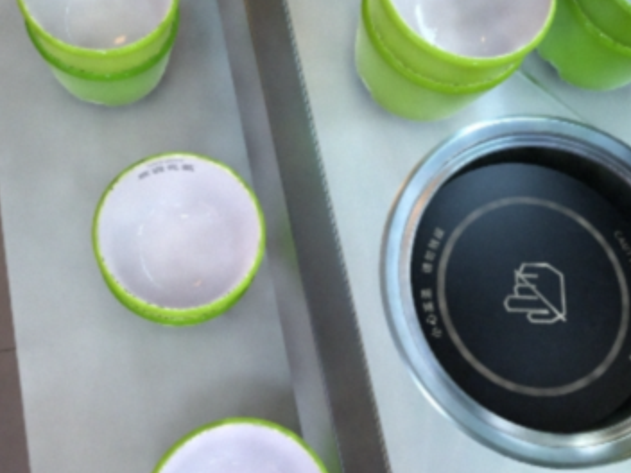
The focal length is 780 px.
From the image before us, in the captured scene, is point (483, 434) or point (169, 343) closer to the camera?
point (483, 434)

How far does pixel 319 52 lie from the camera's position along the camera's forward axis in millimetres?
547

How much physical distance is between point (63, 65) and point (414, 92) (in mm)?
254

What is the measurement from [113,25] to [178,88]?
7.3cm

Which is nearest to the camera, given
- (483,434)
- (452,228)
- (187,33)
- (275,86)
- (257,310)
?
(483,434)

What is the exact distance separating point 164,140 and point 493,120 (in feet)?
0.85

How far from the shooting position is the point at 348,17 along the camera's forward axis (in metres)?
0.56

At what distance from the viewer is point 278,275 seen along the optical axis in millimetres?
578

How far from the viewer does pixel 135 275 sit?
0.55 metres

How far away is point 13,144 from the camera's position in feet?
2.00

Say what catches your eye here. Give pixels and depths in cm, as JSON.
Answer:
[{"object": "round hob well", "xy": [613, 334], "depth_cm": 56.8}]

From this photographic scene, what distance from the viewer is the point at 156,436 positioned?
1.861 feet

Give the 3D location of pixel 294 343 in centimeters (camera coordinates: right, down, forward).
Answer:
(-1.5, 7.6, 55.5)

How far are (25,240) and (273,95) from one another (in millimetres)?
222

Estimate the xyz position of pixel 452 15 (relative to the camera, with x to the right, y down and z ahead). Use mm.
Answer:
(90, -146, 520)

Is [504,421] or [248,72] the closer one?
[504,421]

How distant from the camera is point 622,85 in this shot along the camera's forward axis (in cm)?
56.8

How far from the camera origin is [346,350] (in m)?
0.49
